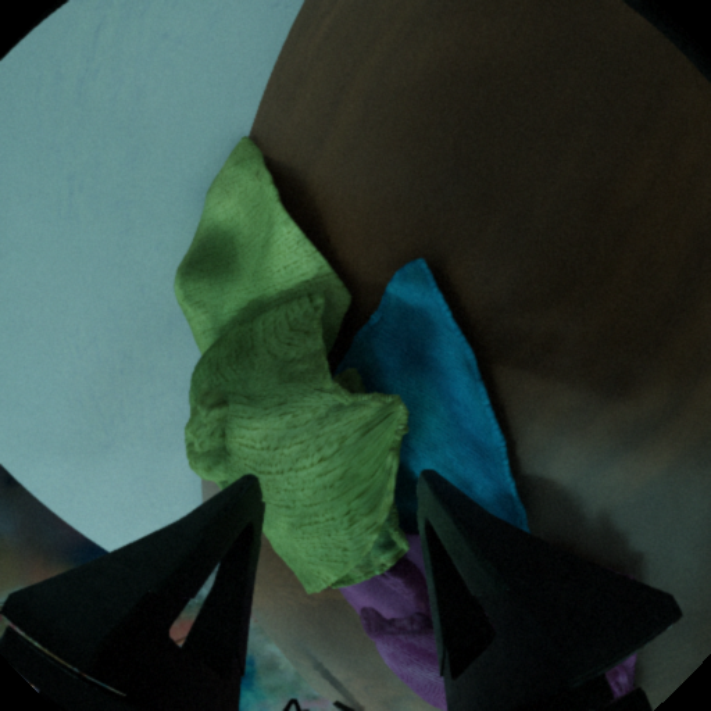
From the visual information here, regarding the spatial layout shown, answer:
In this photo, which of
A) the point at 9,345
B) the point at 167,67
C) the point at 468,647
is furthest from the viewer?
the point at 9,345

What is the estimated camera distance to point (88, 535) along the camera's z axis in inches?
21.04

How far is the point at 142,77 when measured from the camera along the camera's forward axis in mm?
132

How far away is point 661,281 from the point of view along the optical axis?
67mm

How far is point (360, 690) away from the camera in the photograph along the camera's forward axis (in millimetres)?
354

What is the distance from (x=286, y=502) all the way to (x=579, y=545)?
141 millimetres

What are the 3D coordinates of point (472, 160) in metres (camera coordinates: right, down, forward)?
(0.047, -0.078, 0.105)

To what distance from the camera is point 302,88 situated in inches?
6.44

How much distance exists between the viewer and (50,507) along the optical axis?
37.5 centimetres

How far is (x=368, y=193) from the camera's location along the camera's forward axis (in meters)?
0.147

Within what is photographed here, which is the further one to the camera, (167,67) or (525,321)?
(167,67)

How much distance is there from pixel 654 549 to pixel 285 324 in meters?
0.201

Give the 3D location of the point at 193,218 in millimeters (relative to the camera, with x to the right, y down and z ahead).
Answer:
(-156, -132, 261)

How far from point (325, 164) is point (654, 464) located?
21.6 cm

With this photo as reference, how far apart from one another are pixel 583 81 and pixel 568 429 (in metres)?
0.131

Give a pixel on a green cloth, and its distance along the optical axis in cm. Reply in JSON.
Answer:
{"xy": [310, 479], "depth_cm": 13.6}

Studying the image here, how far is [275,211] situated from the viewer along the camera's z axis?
16.9 centimetres

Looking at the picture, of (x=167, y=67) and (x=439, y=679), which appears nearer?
(x=439, y=679)
